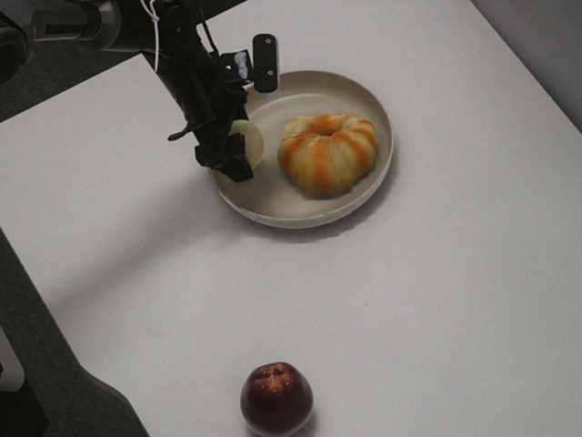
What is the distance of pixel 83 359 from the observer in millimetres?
2269

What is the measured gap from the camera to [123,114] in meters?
2.46

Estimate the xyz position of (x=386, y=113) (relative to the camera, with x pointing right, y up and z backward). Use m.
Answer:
(0.104, 0.115, -2.363)

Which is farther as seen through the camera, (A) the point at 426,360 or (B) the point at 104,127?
(B) the point at 104,127

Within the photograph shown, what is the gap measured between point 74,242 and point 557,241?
52.5 cm

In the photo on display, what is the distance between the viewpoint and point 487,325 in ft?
7.30

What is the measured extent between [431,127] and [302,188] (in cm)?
16.5

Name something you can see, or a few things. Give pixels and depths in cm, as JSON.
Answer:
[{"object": "dark red fruit", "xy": [280, 387], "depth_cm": 212.6}]

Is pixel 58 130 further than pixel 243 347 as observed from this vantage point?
Yes

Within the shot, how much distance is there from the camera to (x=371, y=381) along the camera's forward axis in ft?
7.24

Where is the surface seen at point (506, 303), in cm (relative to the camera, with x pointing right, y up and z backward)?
(22.4, -8.8, -223.8)

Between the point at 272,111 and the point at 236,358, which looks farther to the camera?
the point at 272,111

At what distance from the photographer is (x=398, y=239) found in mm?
2303

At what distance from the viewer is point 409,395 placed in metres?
2.19

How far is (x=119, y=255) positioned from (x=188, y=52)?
0.28 metres

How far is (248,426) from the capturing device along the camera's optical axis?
7.197 ft

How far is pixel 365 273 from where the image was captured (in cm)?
228.4

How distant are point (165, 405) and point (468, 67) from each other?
53.0cm
